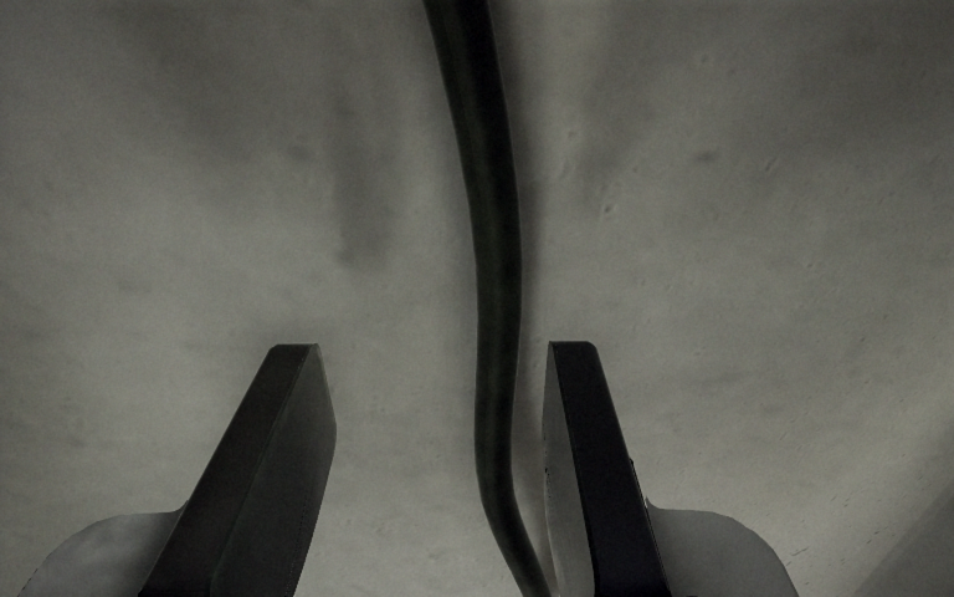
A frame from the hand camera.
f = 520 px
what is distance of the black cable to the camera
[A] 0.038 meters
[B] 0.105 meters
[C] 0.063 meters
[C] 0.063 meters
What left-right shift would put the TCP in line with the black cable? [m]
Right 0.004 meters
Gripper pointing at the spot at pixel (61,156) with under 0.03 meters of offset from its axis?
[A] Yes
[B] No
[B] No
Where does the spot at pixel (219,373) sit laterally compared with the fingertips?
[A] right 0.046 meters
[B] left 0.046 meters
[B] left 0.046 meters
